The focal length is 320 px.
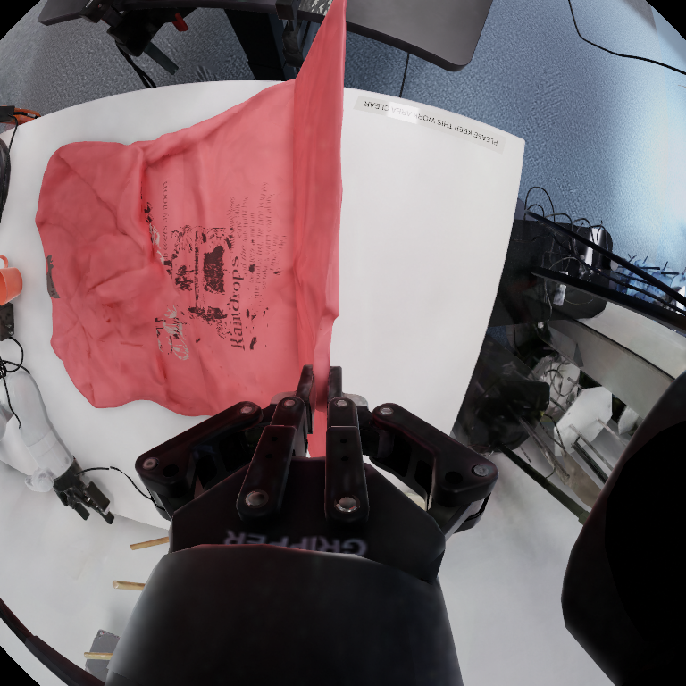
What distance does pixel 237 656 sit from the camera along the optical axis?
0.025 meters

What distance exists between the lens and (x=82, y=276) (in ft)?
1.005

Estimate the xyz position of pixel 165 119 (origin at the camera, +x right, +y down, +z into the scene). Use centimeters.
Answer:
(-20.2, -25.5, 25.5)

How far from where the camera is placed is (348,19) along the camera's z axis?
0.191 meters

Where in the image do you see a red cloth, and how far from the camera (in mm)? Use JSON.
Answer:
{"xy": [142, 276], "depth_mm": 314}

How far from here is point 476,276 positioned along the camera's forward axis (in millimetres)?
347

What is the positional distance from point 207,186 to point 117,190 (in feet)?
0.422

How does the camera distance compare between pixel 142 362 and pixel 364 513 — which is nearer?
pixel 364 513

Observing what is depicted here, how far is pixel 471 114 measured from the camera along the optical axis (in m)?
0.856

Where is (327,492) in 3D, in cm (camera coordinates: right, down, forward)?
(-0.4, 4.2, 8.2)

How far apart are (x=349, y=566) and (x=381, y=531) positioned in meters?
0.035

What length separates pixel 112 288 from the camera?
0.314 m

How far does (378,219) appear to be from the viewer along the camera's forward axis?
0.318 metres

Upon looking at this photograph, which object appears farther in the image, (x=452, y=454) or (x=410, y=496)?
(x=410, y=496)

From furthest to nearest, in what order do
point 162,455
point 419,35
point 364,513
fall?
point 419,35 > point 162,455 > point 364,513

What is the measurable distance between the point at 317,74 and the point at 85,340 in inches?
17.13

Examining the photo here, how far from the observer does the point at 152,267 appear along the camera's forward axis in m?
0.313

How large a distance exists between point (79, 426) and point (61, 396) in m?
0.064
